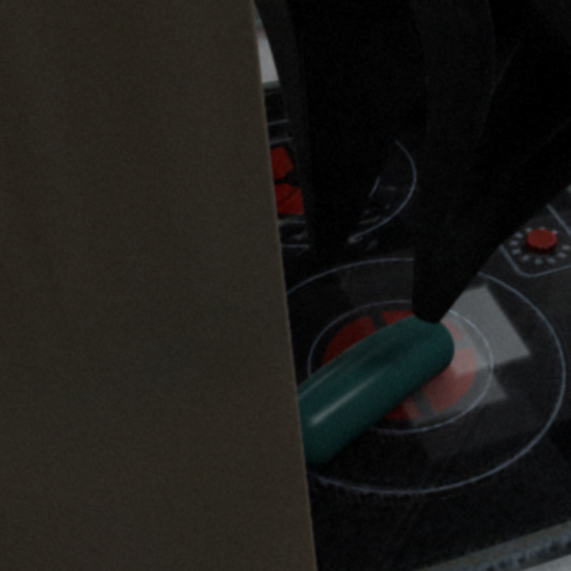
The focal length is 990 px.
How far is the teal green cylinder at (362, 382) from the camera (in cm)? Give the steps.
Actual size ~ 2.3 cm
Endpoints: (340, 353), (387, 413)
Apparent size = sqrt((387 - 340)**2 + (413 - 353)**2) = 76 px
Depth = focal length * actual size / apparent size = 990 * 2.3 / 76 = 30.0 cm
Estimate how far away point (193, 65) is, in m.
0.128
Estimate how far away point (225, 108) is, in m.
0.133
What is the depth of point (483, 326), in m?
0.341
